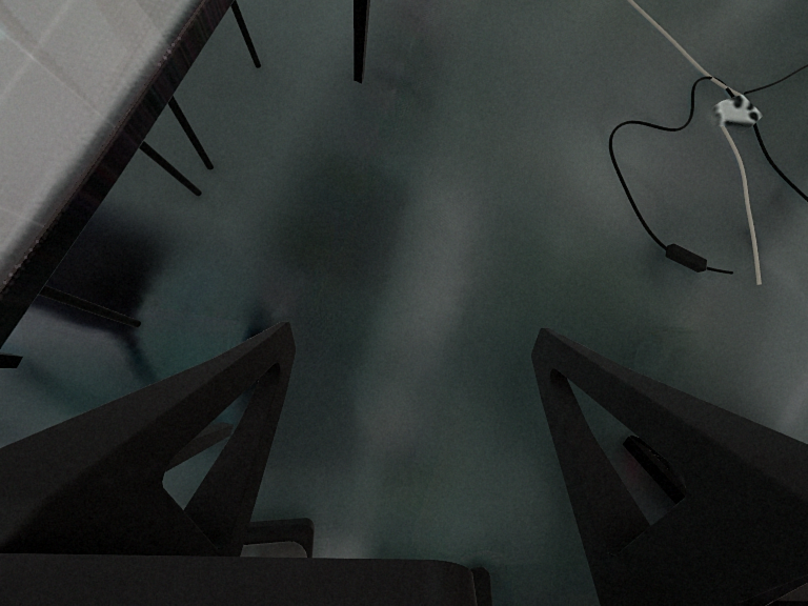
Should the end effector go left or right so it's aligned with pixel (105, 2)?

Horizontally, pixel (105, 2) is offset from the gripper to the left.

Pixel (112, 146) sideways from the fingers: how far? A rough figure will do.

In the left-right direction, pixel (112, 146) is displaced from the claw by 11 centimeters left.

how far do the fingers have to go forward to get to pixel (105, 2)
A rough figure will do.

Only counting the approach direction, pixel (105, 2) is forward of the fingertip plane by 8 centimeters.

